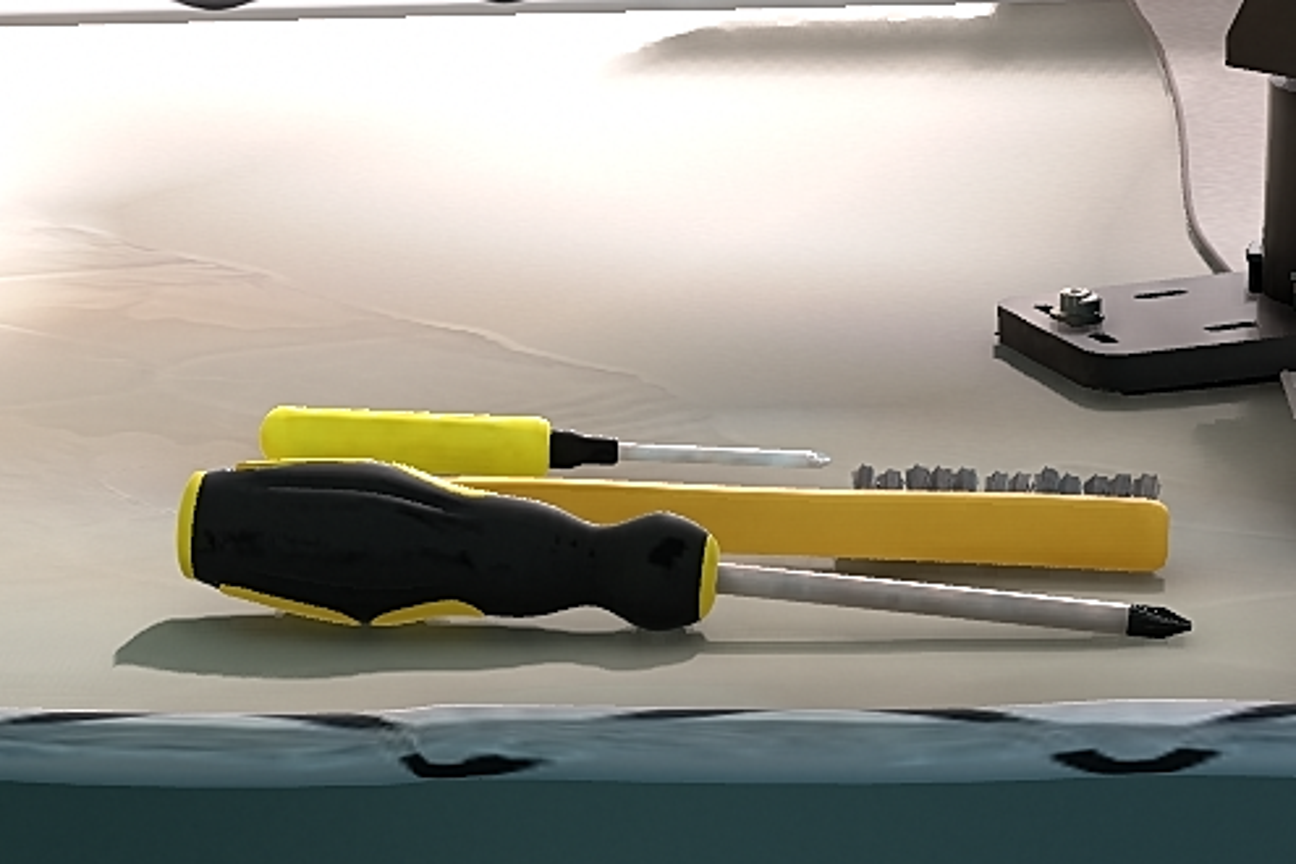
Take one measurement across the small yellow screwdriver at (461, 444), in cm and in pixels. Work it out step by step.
Real size ≈ 13.6 cm
Edges: (259, 436), (832, 460)
Size in pixels = √((832 - 259)² + (460 - 436)²) = 574 px
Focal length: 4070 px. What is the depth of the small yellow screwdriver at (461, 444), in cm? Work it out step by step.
Distance = focal length · real size / size in pixels = 4070 · 13.6 / 574 = 96.4 cm
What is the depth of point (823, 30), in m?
1.467
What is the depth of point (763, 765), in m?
0.741
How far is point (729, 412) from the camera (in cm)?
103.9
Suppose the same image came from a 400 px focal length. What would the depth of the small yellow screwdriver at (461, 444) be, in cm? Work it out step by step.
Distance = focal length · real size / size in pixels = 400 · 13.6 / 574 = 9.5 cm
